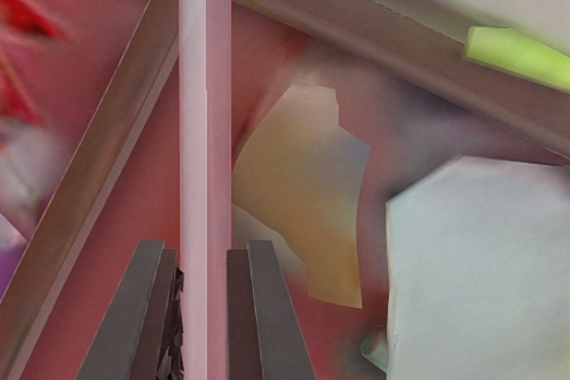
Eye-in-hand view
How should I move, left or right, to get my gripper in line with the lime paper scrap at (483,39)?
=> Right!
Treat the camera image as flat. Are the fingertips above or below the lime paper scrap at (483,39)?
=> In the camera image, the fingertips are below the lime paper scrap at (483,39).
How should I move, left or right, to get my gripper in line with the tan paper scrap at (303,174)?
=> Right!
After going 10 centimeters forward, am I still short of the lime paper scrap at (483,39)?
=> No
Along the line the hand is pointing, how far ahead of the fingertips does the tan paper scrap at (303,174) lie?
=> Around 7.8 centimeters to go.
